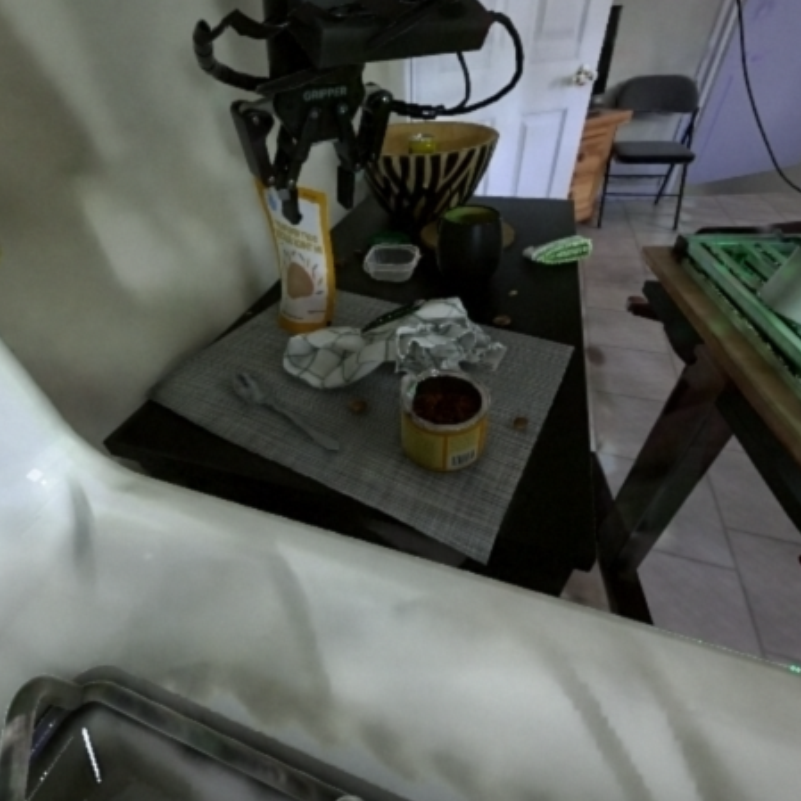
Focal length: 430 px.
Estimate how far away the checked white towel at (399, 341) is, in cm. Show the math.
Actual size ≈ 25.8 cm
Edges: (283, 357), (483, 330)
Size in the image = √((483 - 283)² + (357 - 330)²) = 202 px
Depth = focal length · actual size / size in the image = 430 · 25.8 / 202 = 54.9 cm
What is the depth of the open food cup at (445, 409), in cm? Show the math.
Actual size ≈ 10.3 cm
Edges: (445, 369), (445, 472)
Size in the image = 472 - 369 = 103 px
Depth = focal length · actual size / size in the image = 430 · 10.3 / 103 = 43.0 cm
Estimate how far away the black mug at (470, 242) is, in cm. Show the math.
Actual size ≈ 13.4 cm
Edges: (470, 205), (470, 287)
Size in the image = 287 - 205 = 82 px
Depth = focal length · actual size / size in the image = 430 · 13.4 / 82 = 70.3 cm
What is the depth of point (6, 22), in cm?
33.4
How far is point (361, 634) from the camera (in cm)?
15.4
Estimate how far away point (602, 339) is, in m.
1.806
